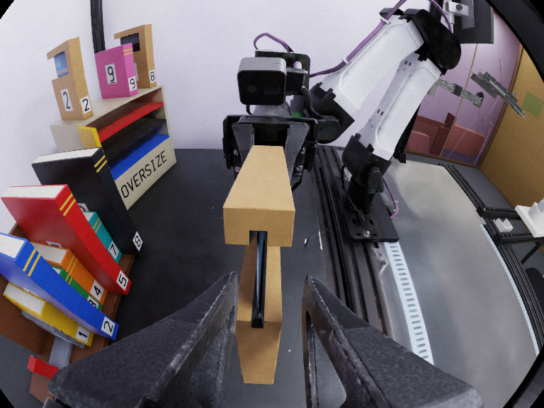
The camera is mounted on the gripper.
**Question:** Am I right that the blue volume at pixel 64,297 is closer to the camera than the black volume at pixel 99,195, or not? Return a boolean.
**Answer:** True

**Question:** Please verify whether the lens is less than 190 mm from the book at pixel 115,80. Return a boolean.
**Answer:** False

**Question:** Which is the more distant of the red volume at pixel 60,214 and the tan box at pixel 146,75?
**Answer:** The tan box.

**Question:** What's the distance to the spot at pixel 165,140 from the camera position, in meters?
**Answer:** 0.531 m.

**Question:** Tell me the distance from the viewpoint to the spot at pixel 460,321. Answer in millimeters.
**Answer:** 279 mm.

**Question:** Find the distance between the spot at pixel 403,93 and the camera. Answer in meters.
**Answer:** 0.291 m.

